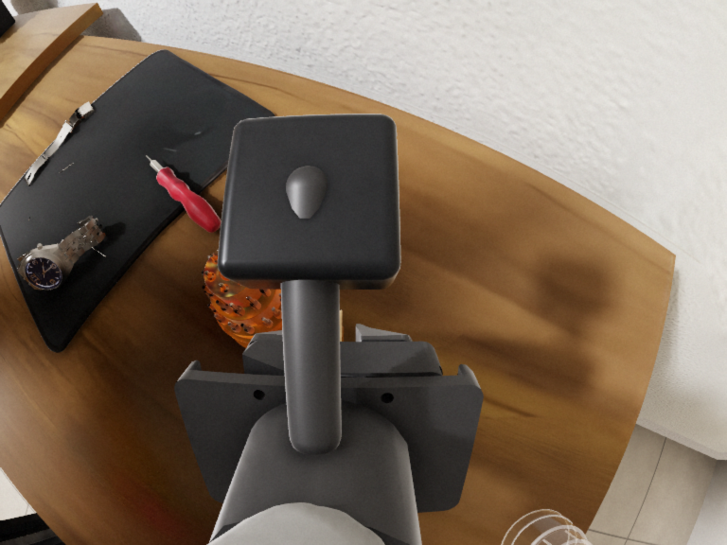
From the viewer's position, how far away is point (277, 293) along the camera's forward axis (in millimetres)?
179

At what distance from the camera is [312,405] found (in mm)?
83

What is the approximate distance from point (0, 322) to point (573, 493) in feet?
1.59

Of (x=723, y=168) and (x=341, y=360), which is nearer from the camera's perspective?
(x=341, y=360)

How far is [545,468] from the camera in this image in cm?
19.6

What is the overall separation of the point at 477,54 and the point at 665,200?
0.23 metres

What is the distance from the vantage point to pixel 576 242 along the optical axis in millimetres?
248

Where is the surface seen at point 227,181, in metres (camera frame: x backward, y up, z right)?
(-0.082, 0.022, -0.032)

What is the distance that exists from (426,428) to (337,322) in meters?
0.05

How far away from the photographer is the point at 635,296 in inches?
9.22

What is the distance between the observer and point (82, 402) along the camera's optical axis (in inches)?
8.09

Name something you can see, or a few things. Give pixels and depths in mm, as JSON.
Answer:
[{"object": "red screwdriver", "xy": [208, 222], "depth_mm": 238}, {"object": "silver folding watch clasp", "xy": [57, 143], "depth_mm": 279}]

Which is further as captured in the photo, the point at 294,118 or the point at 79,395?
the point at 79,395

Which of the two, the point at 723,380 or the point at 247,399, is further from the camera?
the point at 723,380

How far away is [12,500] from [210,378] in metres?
1.60

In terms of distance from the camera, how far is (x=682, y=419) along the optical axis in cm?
65.4

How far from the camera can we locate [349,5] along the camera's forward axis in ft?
0.91

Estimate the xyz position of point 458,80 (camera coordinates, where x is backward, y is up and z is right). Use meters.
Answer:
(-0.303, 0.177, 0.088)
